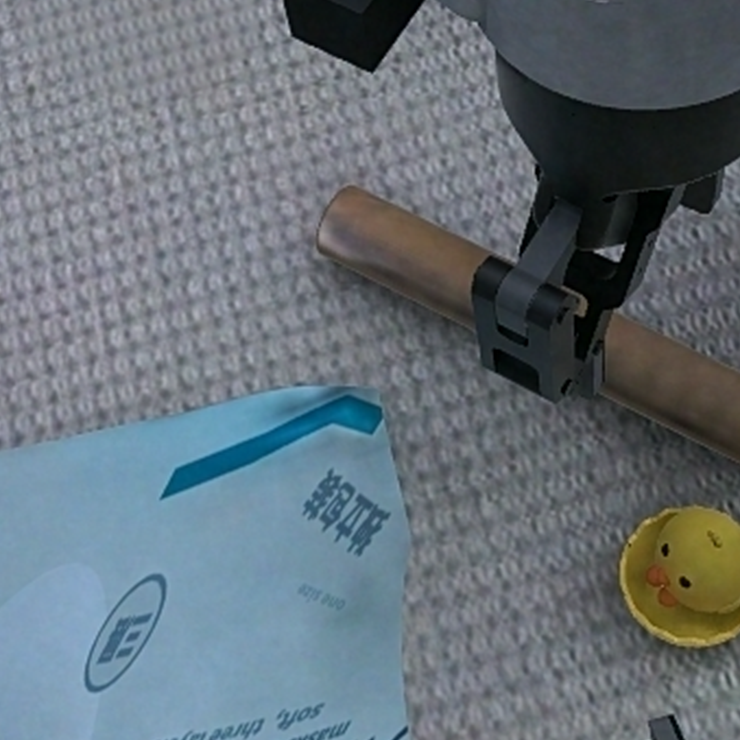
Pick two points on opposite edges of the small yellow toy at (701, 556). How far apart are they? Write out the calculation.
Actual span: about 3.4 cm
Edges: (694, 611), (708, 508)
Span in pixels = sqrt((708 - 694)^2 + (611 - 508)^2) = 104 px
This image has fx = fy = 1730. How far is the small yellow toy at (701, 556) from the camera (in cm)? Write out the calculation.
Depth = focal length * actual span / span in pixels = 1730 * 3.4 / 104 = 56.6 cm
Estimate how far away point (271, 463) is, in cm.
62.3
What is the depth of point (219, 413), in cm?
63.5
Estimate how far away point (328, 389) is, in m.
0.634
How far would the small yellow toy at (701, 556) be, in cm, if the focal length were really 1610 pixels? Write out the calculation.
Depth = focal length * actual span / span in pixels = 1610 * 3.4 / 104 = 52.6 cm
